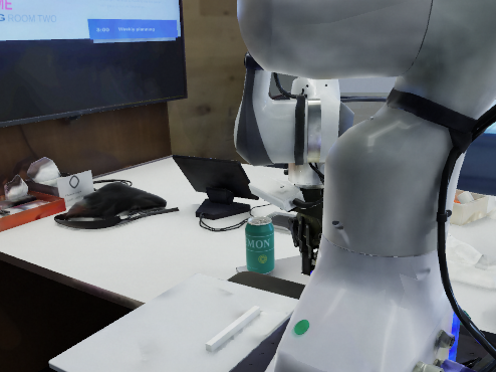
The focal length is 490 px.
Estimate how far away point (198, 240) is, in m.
1.381
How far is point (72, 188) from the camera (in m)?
1.756
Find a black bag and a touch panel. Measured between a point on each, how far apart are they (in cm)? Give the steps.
Black bag: pixel (121, 196), depth ≈ 166.7 cm
Touch panel: pixel (219, 188), depth ≈ 156.7 cm
Difference across the image ≈ 33.0 cm
Depth difference = 166.7 - 156.7 = 10.0 cm
Total distance = sqrt(difference across the image^2 + depth difference^2) = sqrt(33.0^2 + 10.0^2) = 34.5 cm
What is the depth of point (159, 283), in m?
1.143
